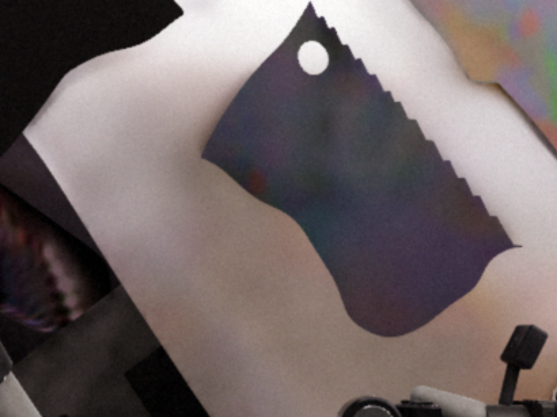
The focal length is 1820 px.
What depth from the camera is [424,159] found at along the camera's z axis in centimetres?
207.9

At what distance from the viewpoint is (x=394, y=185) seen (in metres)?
2.08

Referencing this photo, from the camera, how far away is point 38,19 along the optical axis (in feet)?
7.39

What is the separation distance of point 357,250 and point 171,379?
0.77 metres

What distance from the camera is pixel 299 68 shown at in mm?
2174

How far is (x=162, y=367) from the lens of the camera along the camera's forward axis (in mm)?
2786

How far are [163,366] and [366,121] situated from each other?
2.663 feet

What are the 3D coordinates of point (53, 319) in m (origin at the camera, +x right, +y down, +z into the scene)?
(-0.364, 0.180, 2.941)

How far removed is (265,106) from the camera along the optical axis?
2.15 m

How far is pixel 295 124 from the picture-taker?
7.011 ft

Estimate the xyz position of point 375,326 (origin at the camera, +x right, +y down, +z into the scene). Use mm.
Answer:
(110, 134, 2058)

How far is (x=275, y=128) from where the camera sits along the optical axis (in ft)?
7.01

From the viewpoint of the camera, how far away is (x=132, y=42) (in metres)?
2.23

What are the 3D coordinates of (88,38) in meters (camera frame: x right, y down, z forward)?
(-0.232, -0.208, 2.239)
